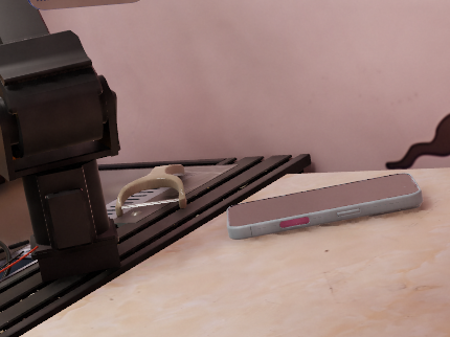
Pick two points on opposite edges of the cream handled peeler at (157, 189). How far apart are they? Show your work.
Actual size ≈ 5.6 cm
Edge pixels: (119, 194), (183, 186)
Apparent size = √((183 - 119)² + (194 - 186)²) = 64 px
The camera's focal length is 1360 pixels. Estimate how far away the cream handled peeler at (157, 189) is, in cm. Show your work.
Distance from the camera = focal length × actual size / apparent size = 1360 × 5.6 / 64 = 119.0 cm
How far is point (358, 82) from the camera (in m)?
1.228
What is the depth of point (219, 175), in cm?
124.5
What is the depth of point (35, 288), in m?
0.993
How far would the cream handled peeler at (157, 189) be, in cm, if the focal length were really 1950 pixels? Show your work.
Distance from the camera = focal length × actual size / apparent size = 1950 × 5.6 / 64 = 170.6 cm
